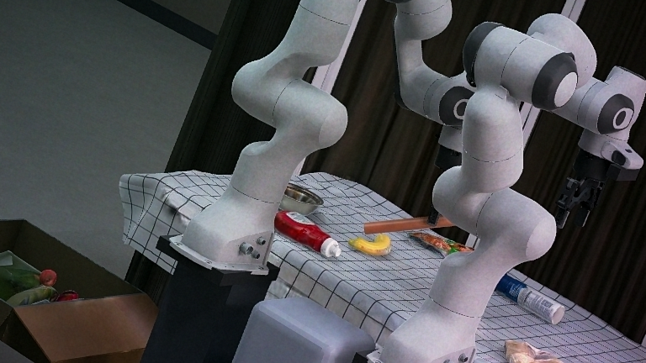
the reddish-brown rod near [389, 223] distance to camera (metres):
4.45
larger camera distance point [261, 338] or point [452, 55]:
point [452, 55]
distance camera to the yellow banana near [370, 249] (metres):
4.59
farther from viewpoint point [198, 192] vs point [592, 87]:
point [198, 192]
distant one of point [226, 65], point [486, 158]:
point [226, 65]
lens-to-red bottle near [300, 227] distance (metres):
4.47
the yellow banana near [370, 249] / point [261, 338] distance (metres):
0.70
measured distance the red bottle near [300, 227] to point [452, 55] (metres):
0.77
